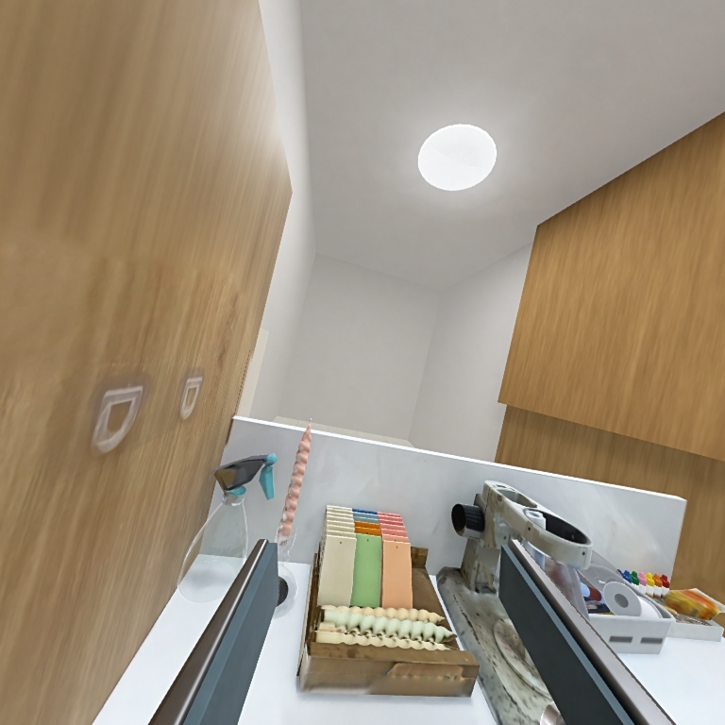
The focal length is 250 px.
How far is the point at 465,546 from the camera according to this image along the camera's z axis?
514mm

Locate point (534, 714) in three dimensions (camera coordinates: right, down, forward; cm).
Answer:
(21.3, 43.4, 30.3)

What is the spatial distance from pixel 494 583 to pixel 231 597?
0.654m

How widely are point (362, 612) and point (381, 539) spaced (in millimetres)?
99

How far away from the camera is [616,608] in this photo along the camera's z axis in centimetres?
46.6

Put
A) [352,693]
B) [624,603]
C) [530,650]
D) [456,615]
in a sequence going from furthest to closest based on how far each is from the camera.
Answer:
[624,603] → [456,615] → [352,693] → [530,650]

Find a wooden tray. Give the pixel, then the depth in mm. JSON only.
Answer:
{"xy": [348, 669], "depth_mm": 295}

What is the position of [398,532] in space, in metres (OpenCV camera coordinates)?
(0.067, 0.312, 0.449)

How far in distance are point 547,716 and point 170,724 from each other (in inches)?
13.80

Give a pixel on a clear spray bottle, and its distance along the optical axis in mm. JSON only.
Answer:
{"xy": [210, 564], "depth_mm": 357}

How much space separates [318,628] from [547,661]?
0.383 metres

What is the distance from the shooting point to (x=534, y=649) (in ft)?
0.226

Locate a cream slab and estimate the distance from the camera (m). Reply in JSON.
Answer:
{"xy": [339, 587], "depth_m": 0.369}

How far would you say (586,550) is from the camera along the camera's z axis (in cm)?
33.9

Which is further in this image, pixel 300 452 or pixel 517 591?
pixel 300 452

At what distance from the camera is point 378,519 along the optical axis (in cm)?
47.2

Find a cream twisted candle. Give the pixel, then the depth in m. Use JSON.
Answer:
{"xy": [412, 613], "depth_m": 0.365}

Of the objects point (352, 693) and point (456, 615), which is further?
point (456, 615)

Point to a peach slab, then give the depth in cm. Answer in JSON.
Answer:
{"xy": [394, 564], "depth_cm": 40.7}

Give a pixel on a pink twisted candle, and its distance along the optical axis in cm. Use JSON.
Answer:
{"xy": [295, 482], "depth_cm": 39.9}

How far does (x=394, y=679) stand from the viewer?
30.5 cm

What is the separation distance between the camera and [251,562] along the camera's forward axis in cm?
7.7

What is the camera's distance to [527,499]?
46.3cm
